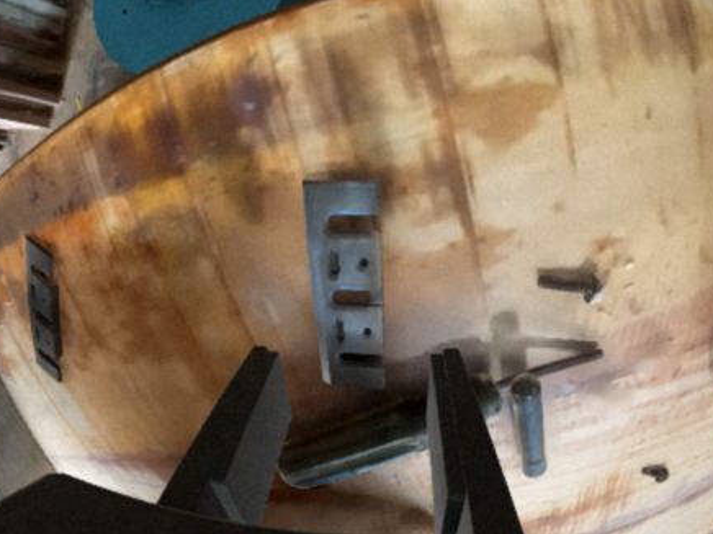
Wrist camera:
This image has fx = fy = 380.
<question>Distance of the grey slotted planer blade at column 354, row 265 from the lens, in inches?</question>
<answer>It's about 5 inches away.</answer>
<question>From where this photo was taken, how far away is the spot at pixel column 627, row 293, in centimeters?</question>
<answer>It's roughly 14 centimeters from the lens.</answer>
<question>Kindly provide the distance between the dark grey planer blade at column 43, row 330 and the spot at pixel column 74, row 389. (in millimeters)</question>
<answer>Close to 44 millimeters.</answer>
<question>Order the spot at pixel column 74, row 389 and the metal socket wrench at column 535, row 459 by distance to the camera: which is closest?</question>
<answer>The metal socket wrench at column 535, row 459.</answer>
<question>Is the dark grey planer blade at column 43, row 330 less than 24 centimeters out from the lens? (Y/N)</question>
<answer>Y.</answer>
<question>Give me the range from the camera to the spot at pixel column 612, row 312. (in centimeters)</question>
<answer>14 centimeters or so.</answer>
